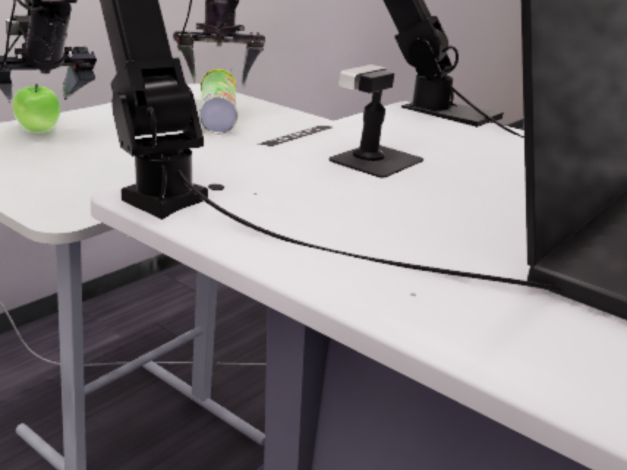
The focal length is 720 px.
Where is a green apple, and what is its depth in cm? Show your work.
Location: (28, 104)
Edge pixels: (26, 86), (48, 131)
Apparent span = √((48 - 26)² + (131 - 86)²) = 50 px
True span ≈ 8.4 cm
Depth = focal length × true span / apparent span = 720 × 8.4 / 50 = 121.0 cm
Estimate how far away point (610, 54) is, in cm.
75.8
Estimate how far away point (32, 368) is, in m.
1.709
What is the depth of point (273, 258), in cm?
67.0
